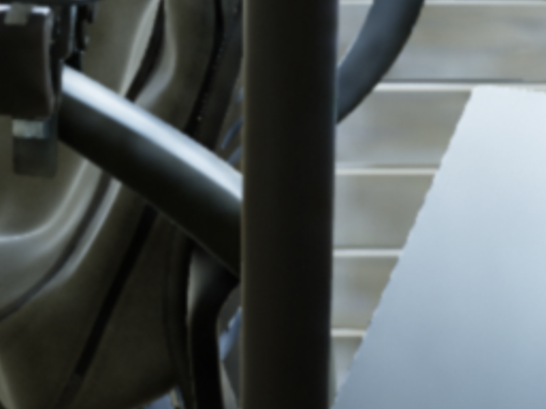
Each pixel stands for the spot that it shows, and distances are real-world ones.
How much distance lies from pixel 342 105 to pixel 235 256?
1.536 ft

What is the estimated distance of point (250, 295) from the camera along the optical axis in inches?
35.86

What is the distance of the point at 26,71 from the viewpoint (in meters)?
1.249

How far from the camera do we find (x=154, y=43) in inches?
61.15

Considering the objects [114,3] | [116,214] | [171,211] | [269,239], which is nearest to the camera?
[269,239]

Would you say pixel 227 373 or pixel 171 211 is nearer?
pixel 171 211

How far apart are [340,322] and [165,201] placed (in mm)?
835

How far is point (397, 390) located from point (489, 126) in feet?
0.858

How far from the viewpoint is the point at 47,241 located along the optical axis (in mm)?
1575

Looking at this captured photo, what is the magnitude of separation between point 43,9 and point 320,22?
1.341 feet

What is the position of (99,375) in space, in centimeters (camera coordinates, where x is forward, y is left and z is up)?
(151.0, 9.9, -9.7)

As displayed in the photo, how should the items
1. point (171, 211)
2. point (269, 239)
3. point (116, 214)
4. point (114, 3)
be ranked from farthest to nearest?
point (114, 3)
point (116, 214)
point (171, 211)
point (269, 239)

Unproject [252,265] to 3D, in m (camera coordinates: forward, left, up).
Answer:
(0.904, 0.007, -0.021)

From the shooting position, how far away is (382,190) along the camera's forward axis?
210.2cm

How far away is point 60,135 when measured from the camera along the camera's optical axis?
1.313 metres

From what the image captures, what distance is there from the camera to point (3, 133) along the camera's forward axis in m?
1.710

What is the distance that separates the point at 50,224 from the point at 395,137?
0.519 m

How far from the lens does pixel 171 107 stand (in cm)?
150.0

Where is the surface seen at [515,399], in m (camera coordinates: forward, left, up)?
(1.176, -0.107, -0.086)

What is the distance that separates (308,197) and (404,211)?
122.9 centimetres

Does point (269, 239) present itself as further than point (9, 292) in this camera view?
No

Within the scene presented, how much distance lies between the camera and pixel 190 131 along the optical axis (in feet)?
4.919
